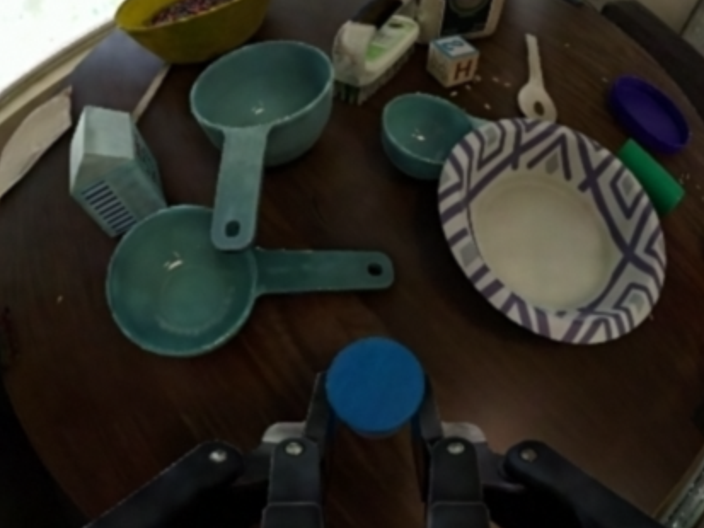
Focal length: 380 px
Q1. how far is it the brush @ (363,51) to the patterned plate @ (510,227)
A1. roughly 0.154 metres

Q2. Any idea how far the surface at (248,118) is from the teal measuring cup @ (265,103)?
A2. roughly 0.018 metres

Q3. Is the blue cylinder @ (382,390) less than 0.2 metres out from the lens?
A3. yes

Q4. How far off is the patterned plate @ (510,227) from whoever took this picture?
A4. roughly 0.224 metres

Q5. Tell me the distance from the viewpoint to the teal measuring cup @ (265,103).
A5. roughly 0.265 metres

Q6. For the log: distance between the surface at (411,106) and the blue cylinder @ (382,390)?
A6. roughly 0.195 metres

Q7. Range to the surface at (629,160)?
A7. roughly 0.219 metres

